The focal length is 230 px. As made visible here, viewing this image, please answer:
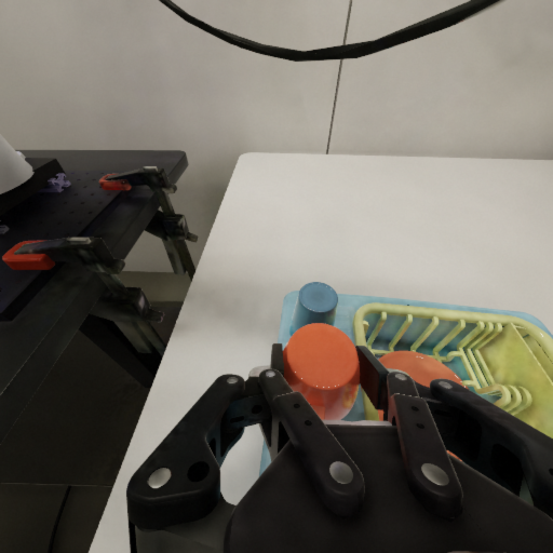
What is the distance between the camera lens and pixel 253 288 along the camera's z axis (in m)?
0.388

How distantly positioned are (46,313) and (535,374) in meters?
0.441

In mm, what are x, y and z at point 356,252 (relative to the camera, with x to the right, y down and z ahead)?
(160, -48, 458)

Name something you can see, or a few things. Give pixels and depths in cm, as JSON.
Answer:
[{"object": "yellow green drying rack", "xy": [504, 361], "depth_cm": 22.3}]

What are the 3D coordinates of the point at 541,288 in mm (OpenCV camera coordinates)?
(458, 21, 397)

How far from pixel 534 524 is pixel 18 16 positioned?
1.202 m

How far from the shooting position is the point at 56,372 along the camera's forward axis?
0.737 metres

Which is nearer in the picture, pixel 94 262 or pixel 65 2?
pixel 94 262

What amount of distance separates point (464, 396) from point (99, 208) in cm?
42.2

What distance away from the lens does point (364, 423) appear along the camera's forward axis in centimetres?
8.7

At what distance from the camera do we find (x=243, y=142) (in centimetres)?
81.8

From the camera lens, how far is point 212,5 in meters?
0.590

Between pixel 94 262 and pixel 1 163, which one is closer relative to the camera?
pixel 94 262

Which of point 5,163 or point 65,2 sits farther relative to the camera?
point 65,2

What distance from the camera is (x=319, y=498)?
0.197 ft

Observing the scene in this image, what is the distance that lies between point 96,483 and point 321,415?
75.7 centimetres

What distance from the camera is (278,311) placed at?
35.7 cm

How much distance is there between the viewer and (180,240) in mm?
450
